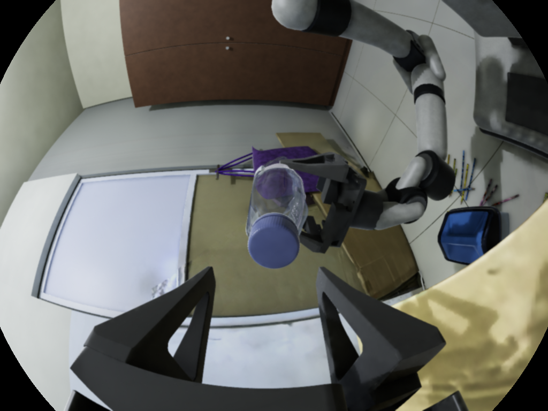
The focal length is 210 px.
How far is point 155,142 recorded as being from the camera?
1.259 m

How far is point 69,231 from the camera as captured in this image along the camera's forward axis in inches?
30.72

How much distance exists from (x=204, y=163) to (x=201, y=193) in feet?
0.696

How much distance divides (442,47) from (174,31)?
65.27 inches

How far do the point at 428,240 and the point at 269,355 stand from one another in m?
0.870

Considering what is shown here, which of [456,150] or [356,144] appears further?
[356,144]

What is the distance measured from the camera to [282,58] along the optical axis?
131.5 centimetres

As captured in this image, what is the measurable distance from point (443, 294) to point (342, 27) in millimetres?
367

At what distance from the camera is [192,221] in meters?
0.959

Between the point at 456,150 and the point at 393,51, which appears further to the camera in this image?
the point at 456,150

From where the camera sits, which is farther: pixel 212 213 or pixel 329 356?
pixel 212 213

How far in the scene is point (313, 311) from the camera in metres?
0.756

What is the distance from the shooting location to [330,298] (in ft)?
0.287

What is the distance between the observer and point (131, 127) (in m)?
1.366

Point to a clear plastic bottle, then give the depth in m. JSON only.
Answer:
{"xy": [269, 182], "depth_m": 0.154}

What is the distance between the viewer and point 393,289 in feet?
2.507

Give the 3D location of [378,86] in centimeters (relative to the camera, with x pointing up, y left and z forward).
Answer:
(77.2, -67.7, 107.3)

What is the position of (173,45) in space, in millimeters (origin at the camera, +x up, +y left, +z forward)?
(1188, 747, 1076)
